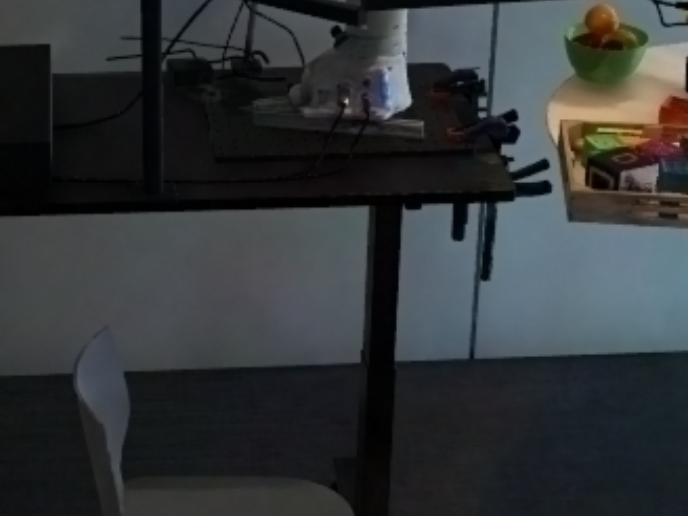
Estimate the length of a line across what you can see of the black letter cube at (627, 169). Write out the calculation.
Actual span ≈ 11.0 cm
Edges: (585, 169), (658, 169)
Apparent span = 658 - 585 = 73 px
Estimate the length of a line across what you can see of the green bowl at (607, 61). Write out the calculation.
Actual span ≈ 13.8 cm
Edges: (566, 53), (643, 53)
Apparent span = 643 - 566 = 77 px
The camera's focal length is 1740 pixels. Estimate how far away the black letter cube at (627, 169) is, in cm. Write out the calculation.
Distance = focal length · actual span / apparent span = 1740 · 11.0 / 73 = 262.2 cm
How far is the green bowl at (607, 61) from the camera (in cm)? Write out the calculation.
Distance = focal length · actual span / apparent span = 1740 · 13.8 / 77 = 311.8 cm
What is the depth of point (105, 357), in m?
3.009
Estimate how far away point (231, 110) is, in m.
3.245
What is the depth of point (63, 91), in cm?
338.5
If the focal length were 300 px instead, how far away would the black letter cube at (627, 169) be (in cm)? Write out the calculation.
Distance = focal length · actual span / apparent span = 300 · 11.0 / 73 = 45.2 cm
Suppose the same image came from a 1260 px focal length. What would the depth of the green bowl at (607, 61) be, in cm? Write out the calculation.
Distance = focal length · actual span / apparent span = 1260 · 13.8 / 77 = 225.8 cm
